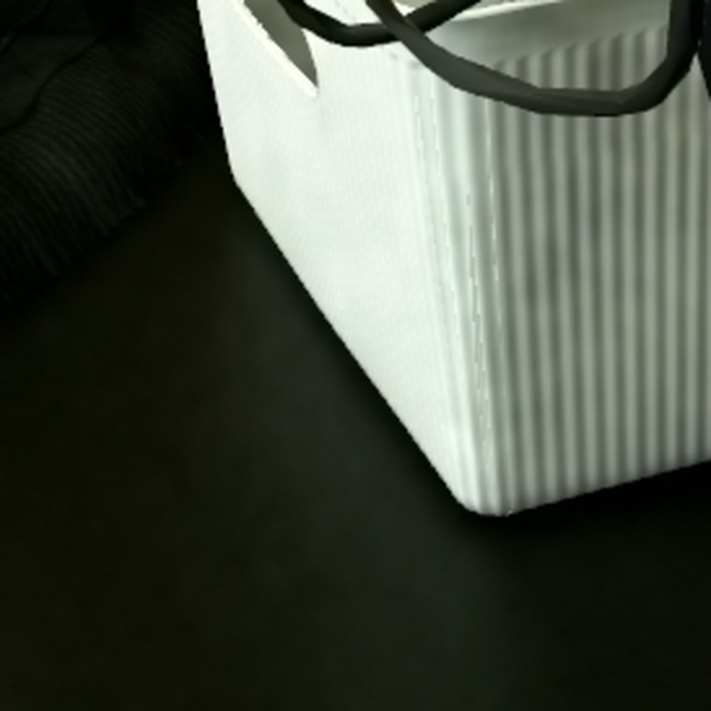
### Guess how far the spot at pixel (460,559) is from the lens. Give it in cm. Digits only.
61.6

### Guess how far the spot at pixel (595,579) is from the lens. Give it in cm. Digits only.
60.1

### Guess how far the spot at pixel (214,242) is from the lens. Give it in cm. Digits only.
80.3

